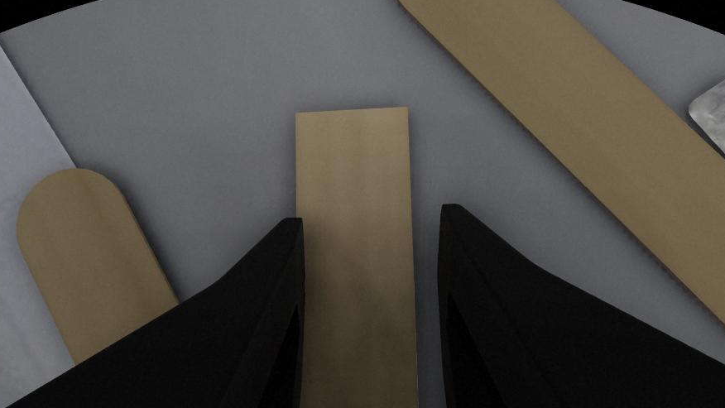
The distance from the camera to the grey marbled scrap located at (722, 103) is 0.143 meters.
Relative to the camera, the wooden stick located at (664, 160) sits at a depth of 0.142 meters.
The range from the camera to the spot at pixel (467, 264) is 0.107 meters.
